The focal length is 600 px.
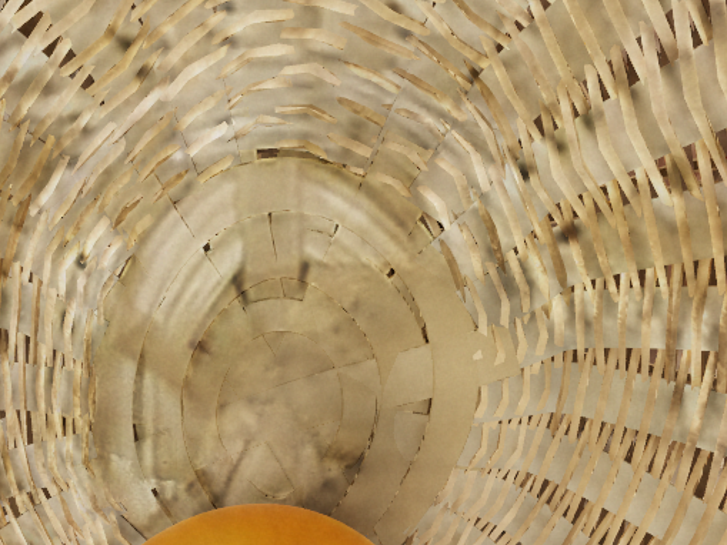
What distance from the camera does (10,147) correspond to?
0.080 metres

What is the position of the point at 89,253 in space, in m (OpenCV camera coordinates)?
(-0.042, -0.003, 0.089)

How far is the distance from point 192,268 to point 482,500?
0.066 metres

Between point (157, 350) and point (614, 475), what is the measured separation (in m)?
0.077

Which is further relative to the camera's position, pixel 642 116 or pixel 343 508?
pixel 343 508

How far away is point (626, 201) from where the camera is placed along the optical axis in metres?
0.096

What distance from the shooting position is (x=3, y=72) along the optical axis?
0.246ft

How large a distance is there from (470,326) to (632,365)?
0.024 metres

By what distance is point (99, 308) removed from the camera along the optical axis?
0.091 m

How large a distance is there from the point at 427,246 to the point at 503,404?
0.030 m

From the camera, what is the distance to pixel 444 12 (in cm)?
8.2

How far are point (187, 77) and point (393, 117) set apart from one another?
28mm

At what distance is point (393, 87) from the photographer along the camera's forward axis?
8.6 cm

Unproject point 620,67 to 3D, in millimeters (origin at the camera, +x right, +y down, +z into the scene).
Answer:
(28, -22, 76)

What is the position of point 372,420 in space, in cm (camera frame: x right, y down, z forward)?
(0.1, 2.6, 10.2)

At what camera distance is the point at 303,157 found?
8.8 cm

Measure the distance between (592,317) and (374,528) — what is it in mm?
53

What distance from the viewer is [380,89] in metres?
0.086

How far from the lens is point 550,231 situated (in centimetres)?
9.2

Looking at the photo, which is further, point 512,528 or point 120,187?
point 512,528
